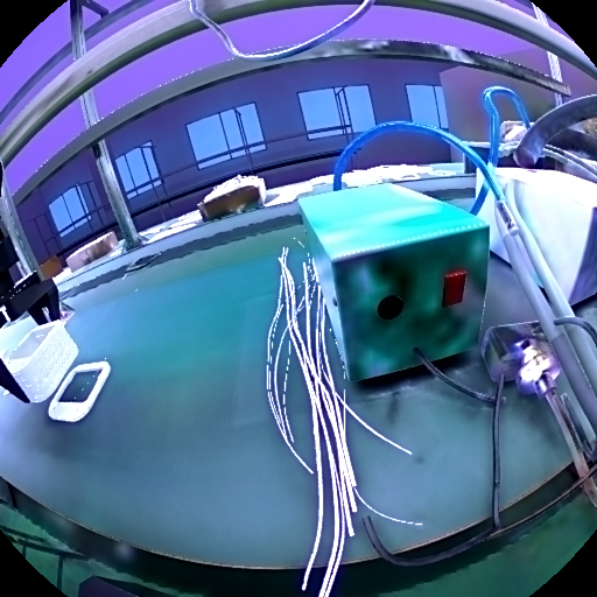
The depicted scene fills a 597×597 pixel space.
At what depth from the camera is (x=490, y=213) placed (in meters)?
0.24

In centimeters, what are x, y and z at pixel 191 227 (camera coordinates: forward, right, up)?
(75.5, -33.7, 22.3)

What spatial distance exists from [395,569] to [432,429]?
0.79 m

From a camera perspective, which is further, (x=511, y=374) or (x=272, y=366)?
(x=272, y=366)

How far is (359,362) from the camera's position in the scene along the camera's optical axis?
0.481ft

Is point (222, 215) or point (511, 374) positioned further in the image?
point (222, 215)

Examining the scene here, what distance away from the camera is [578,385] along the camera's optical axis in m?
0.07

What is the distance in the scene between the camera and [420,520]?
0.274ft

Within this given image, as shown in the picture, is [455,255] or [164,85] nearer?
[455,255]

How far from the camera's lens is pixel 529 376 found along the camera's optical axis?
0.10m

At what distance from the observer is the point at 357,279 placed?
0.382 ft

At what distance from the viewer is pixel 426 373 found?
15.9 centimetres

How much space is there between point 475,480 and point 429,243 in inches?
5.00

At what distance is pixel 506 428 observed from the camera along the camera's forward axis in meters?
0.10

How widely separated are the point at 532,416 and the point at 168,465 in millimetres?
238

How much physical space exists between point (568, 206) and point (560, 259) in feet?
0.16

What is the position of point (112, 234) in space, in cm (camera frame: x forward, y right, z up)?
(95.7, -85.3, 29.2)
